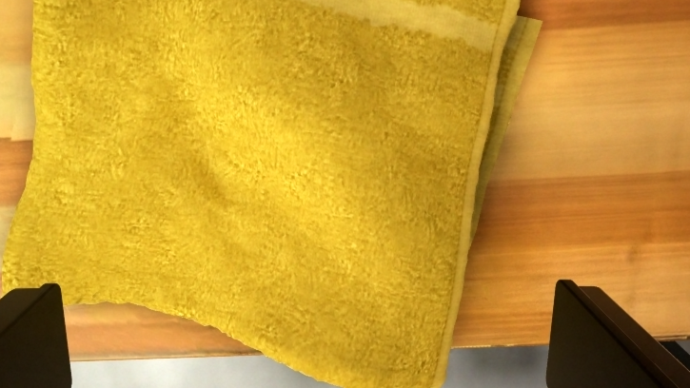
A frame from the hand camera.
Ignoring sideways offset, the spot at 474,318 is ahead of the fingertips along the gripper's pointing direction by 119 millimeters.
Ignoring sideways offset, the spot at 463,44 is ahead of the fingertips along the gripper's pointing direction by 103 millimeters.
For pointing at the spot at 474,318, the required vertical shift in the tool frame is down.
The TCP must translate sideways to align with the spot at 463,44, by 54 millimeters right.
